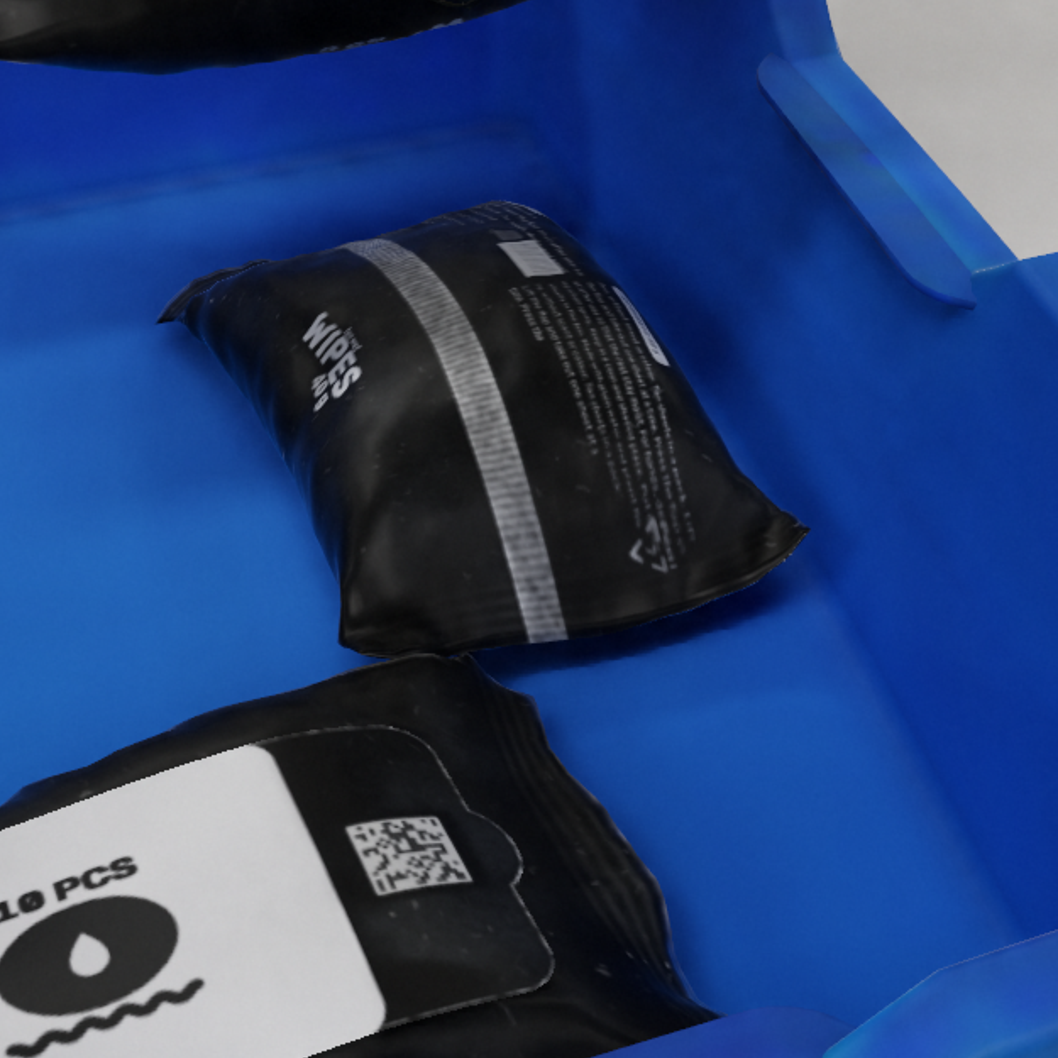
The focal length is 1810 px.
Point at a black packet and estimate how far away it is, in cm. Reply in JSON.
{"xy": [525, 386], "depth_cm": 30.4}
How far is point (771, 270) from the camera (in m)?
0.323
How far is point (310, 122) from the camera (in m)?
0.405
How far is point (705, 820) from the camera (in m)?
0.287
